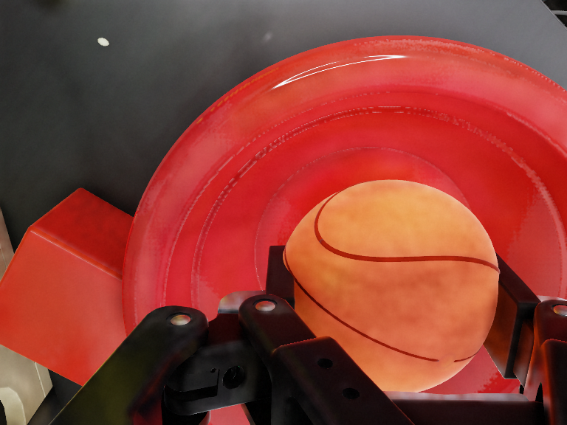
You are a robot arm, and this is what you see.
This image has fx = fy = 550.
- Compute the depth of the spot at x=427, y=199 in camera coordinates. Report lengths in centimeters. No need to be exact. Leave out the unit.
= 14
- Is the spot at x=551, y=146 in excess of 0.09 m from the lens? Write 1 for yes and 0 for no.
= 1
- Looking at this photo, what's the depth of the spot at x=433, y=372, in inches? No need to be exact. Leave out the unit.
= 5
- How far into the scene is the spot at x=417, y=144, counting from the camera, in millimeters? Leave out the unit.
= 203
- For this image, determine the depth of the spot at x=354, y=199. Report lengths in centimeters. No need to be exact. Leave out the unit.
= 15
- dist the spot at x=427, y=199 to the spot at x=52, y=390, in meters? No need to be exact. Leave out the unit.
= 0.20
